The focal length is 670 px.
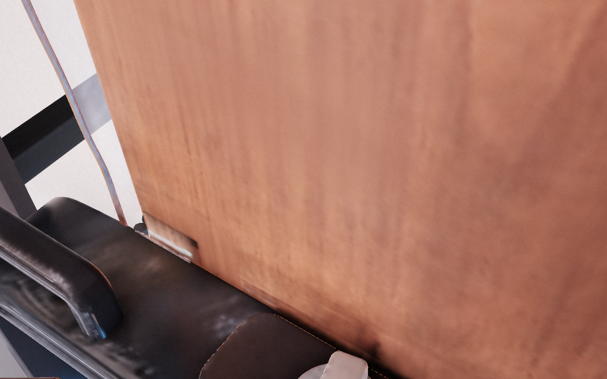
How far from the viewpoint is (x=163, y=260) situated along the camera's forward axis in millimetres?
227

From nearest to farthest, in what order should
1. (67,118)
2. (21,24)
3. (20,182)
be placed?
(20,182) → (67,118) → (21,24)

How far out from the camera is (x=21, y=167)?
44.9cm

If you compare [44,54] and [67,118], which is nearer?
[67,118]

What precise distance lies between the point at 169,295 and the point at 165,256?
0.054 feet

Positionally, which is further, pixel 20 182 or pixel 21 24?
pixel 21 24

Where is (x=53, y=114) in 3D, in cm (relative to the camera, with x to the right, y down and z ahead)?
(-17.6, -5.3, 47.1)

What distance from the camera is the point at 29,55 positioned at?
1.83 m

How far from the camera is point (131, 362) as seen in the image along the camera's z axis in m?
0.20

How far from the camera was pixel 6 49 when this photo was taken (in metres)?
1.89

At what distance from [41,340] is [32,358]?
6.2cm

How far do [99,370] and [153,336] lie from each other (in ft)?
0.06

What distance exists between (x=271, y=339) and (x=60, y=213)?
10.0cm

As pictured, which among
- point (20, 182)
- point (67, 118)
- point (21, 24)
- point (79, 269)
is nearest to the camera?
point (79, 269)

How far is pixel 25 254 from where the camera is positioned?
7.87 inches

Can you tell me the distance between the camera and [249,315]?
0.21 m

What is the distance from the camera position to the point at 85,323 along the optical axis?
7.87 inches

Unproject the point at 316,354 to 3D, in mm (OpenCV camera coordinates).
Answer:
(4, 48, 195)

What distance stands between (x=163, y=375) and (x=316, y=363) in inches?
1.78

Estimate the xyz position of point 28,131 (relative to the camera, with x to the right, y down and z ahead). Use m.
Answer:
(-0.188, -0.039, 0.459)

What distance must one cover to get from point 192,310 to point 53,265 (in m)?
0.04

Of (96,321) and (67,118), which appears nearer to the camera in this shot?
(96,321)

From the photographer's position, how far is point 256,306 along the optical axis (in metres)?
0.21
